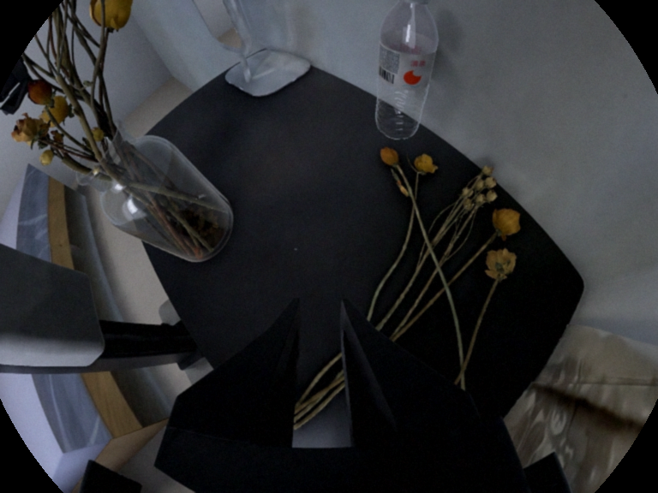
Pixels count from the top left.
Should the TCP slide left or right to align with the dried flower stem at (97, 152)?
It's left for the dried flower stem at (97, 152).

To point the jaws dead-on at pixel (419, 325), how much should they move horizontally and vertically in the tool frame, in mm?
The alignment correction needed for pixel (419, 325) in the gripper frame is 108 millimetres right and 119 millimetres down.

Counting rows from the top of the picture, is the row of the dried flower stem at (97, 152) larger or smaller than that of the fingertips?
The row number is smaller for the dried flower stem at (97, 152).

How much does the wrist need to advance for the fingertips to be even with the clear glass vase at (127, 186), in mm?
81 millimetres ahead.

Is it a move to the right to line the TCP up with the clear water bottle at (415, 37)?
yes

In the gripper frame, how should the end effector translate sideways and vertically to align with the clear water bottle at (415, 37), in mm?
To center the clear water bottle at (415, 37) on the tool axis, the gripper moves 92 millimetres right and 175 millimetres up.

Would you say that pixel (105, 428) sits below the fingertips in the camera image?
Yes.

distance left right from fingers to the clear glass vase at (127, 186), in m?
Roughly 0.162 metres left for the clear glass vase at (127, 186).

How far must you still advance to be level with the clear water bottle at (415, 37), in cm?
Looks like 15.2 centimetres.

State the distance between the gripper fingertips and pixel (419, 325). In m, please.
It's 0.185 metres.

